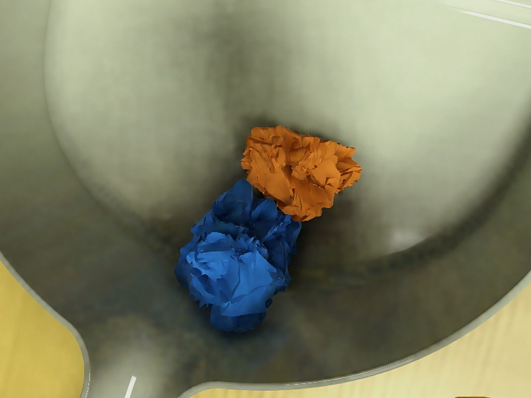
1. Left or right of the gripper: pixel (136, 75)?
left
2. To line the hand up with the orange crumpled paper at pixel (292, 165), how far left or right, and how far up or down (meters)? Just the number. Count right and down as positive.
+0.010, -0.019
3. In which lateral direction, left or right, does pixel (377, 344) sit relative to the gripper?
right
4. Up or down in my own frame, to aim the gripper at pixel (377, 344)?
down
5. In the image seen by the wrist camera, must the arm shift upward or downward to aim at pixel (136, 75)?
up
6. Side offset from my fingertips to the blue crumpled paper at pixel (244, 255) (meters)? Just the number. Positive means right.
-0.006
